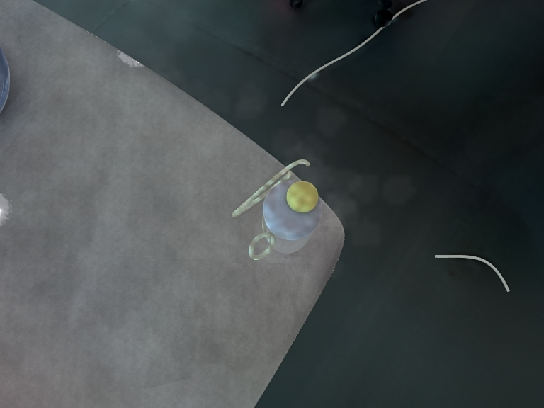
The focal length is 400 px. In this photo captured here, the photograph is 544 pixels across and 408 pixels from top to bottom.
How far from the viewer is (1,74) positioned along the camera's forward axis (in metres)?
0.741

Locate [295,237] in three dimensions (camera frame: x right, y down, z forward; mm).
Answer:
(30, 43, 512)

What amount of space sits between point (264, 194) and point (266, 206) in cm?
6.1

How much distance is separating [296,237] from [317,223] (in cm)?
3.3

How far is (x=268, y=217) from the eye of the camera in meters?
0.507

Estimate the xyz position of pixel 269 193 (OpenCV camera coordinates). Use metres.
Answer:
(-0.003, -0.014, 0.516)

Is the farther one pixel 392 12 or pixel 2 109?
pixel 392 12

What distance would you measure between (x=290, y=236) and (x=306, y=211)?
0.128 ft

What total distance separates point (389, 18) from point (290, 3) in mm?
405

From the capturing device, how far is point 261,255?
513 millimetres

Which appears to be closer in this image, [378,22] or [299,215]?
[299,215]

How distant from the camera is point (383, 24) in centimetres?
161.8

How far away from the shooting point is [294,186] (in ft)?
1.640

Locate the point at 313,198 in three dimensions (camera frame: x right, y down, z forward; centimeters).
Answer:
(5.1, -0.7, 49.6)

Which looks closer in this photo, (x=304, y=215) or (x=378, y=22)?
(x=304, y=215)

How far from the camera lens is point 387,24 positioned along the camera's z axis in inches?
63.81

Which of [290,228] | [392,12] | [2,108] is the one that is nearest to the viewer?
[290,228]

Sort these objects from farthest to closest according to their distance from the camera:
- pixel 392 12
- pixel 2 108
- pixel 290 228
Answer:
pixel 392 12
pixel 2 108
pixel 290 228

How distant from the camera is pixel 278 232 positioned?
1.672 ft

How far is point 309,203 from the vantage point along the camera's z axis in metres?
0.494

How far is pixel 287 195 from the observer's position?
50.3 cm

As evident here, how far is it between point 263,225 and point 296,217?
0.265ft

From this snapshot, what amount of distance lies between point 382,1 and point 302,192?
4.504 ft
